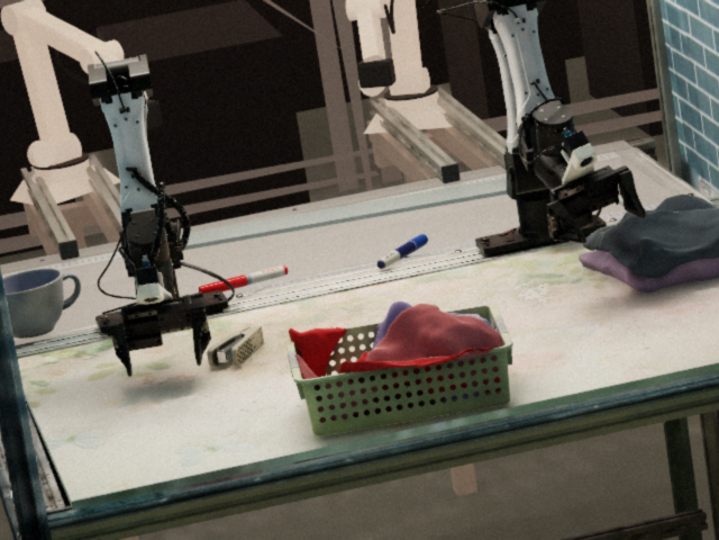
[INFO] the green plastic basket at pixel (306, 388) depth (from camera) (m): 4.30
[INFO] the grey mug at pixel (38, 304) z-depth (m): 4.95
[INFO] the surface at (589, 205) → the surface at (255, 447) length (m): 0.72
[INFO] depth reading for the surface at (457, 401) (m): 4.32
